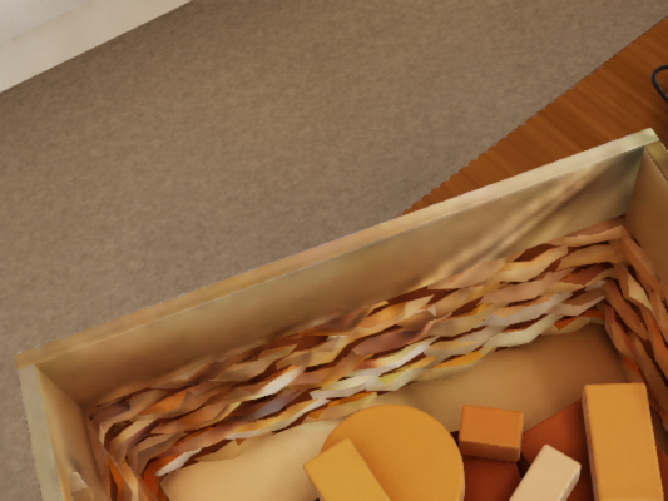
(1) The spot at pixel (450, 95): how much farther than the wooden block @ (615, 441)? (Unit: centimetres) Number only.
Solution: 119.2
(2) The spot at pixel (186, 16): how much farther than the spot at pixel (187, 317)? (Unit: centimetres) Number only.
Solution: 138.3
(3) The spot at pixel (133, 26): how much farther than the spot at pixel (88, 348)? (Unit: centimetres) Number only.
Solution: 138.3
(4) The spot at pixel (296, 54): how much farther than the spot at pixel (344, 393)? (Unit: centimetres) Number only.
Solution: 122.3
